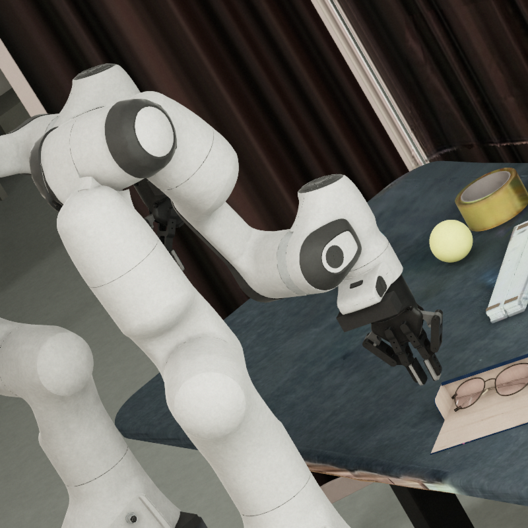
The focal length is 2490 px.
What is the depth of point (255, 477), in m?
3.299
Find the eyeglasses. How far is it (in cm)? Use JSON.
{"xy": [504, 386], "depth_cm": 362.9}
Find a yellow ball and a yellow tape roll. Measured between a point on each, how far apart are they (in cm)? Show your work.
Yellow ball: pixel (445, 241), depth ≈ 416.8 cm
Yellow tape roll: pixel (480, 213), depth ≈ 425.5 cm
Difference in the image plane ≈ 7.8 cm
Depth difference = 425.5 - 416.8 = 8.7 cm
Distance = √(difference in the image plane² + depth difference²) = √(7.8² + 8.7²) = 11.7 cm
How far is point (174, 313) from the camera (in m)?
3.227
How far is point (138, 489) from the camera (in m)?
3.747
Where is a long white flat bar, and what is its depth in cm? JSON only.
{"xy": [512, 286], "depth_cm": 394.0}
